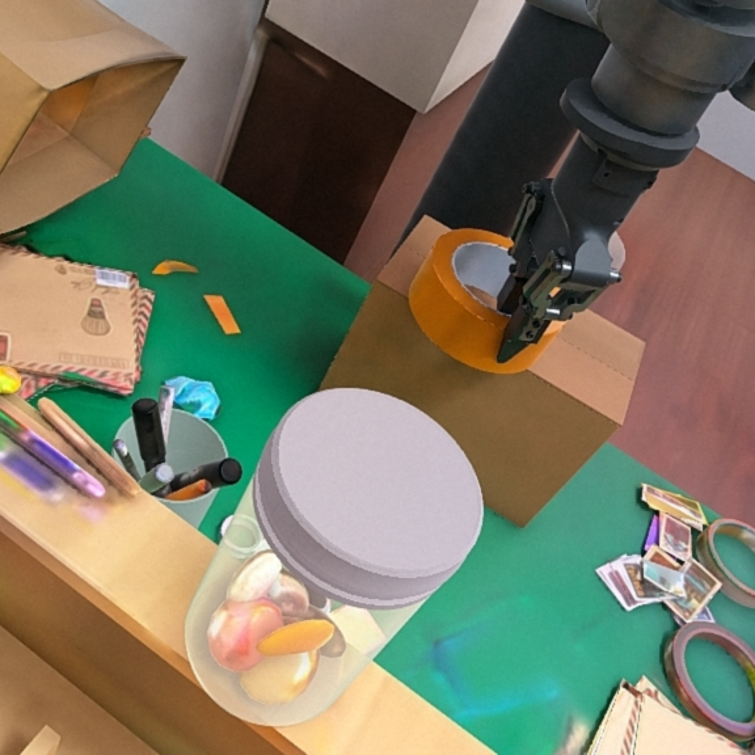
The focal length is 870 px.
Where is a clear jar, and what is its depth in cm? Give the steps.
Pixel: (248, 658)
Endpoints: (207, 569), (357, 675)
Size in the image = √((357 - 207)² + (675 - 569)²) = 184 px
Real size ≈ 7.7 cm
Depth = focal length × real size / size in the image = 870 × 7.7 / 184 = 36.4 cm
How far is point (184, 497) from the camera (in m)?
0.580
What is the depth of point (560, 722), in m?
0.666
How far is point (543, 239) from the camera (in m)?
0.554
